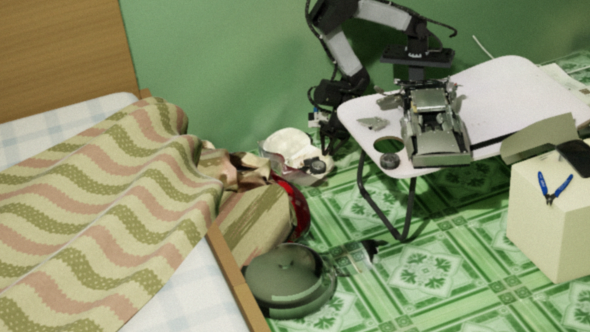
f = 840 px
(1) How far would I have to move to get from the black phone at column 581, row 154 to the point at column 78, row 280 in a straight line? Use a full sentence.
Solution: The distance of the black phone at column 581, row 154 from the point at column 78, row 280 is about 1.25 m.
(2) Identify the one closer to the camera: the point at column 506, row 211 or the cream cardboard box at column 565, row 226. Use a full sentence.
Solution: In the depth comparison of the point at column 506, row 211 and the cream cardboard box at column 565, row 226, the closer one is the cream cardboard box at column 565, row 226.
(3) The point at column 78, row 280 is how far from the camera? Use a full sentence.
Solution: The camera is separated from the point at column 78, row 280 by 1.65 m.
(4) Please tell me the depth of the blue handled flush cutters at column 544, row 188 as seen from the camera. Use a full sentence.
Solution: The blue handled flush cutters at column 544, row 188 are at a depth of 2.00 m.
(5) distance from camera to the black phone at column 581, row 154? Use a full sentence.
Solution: The distance between the lens and the black phone at column 581, row 154 is 2.09 m.
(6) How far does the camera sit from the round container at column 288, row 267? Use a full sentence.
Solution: Measured from the camera, the round container at column 288, row 267 is 2.10 m away.
